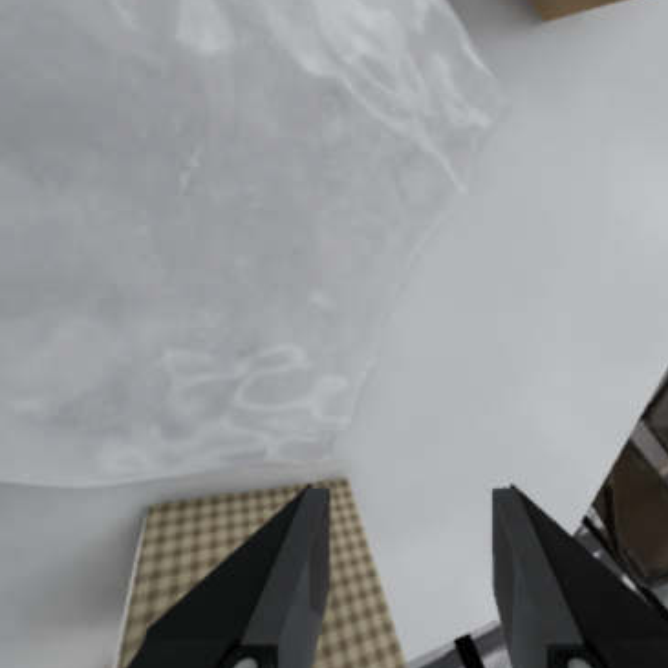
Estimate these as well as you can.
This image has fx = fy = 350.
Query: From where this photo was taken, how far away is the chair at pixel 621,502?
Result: About 1111 mm from the camera.
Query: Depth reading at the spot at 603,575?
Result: 73 mm or so.
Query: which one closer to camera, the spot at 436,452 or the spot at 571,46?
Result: Pretty sure it's the spot at 571,46.
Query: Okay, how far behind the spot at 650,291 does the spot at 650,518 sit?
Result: 840 mm.
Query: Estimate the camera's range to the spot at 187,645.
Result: Its depth is about 79 mm.
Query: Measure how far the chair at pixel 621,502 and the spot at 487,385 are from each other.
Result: Just about 1292 mm.
